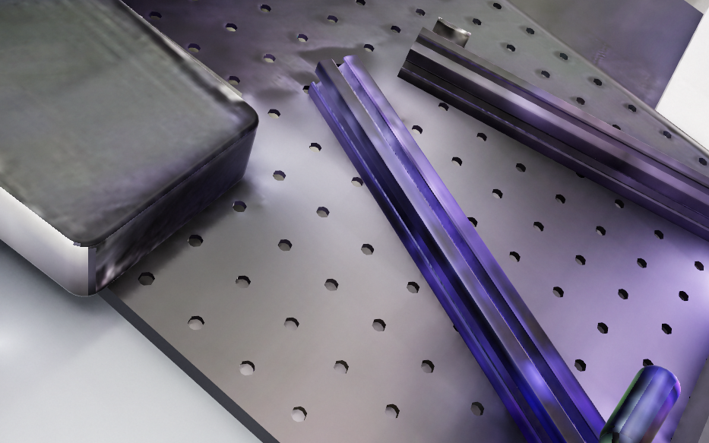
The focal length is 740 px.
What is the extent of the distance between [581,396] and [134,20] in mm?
229

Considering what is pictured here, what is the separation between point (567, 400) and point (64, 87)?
22.0 centimetres

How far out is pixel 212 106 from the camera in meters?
0.288

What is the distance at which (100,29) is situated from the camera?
29.2cm

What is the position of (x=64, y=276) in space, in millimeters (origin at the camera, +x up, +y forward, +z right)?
(-19, 258, -100)

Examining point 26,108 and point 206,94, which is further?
point 206,94

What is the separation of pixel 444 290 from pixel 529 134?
0.117 meters

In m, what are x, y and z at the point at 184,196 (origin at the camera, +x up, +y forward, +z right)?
(0.009, 0.275, -0.062)

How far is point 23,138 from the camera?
0.836 ft

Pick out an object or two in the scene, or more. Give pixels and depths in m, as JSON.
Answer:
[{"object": "rectangular box", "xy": [86, 106], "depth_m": 0.270}]

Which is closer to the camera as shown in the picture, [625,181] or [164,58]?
[164,58]

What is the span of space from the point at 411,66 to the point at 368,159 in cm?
7.5

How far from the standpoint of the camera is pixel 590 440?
0.277m

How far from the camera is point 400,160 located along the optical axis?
1.083 ft

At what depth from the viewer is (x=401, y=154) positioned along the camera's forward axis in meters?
0.331

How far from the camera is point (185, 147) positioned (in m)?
0.273

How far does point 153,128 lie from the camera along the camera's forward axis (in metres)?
0.274

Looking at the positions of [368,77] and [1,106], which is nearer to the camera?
[1,106]
